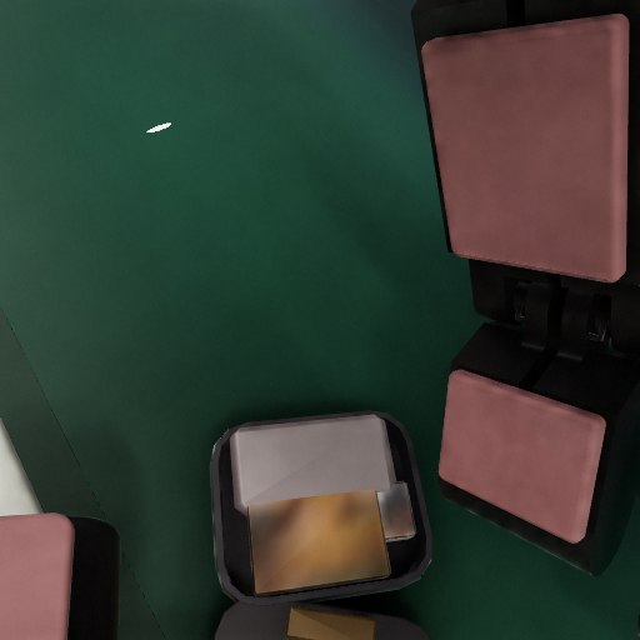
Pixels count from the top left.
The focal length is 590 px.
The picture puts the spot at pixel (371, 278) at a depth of 15.0 cm.
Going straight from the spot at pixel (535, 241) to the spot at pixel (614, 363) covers 2.3 cm.
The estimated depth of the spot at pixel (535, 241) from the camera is 7.5 cm.
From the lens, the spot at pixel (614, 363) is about 8.3 cm away.
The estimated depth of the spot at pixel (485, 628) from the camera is 11.5 cm.
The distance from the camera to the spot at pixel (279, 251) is 15.1 cm.
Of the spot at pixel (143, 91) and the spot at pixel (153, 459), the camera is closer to the spot at pixel (153, 459).
